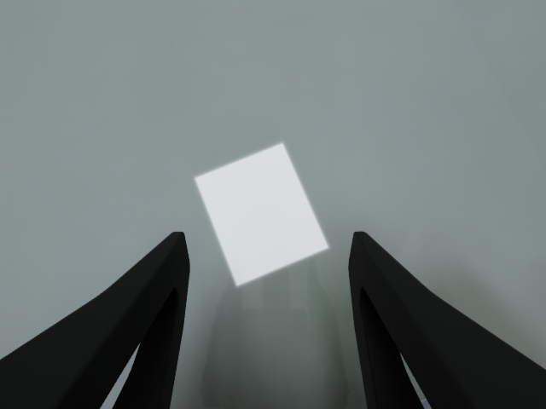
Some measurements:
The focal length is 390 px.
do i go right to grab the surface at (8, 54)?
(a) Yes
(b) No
b
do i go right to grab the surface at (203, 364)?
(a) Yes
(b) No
b
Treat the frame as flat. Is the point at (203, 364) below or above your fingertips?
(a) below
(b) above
a
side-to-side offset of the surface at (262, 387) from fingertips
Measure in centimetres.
Left by 0.3 centimetres
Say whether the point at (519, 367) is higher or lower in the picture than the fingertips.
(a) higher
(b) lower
b
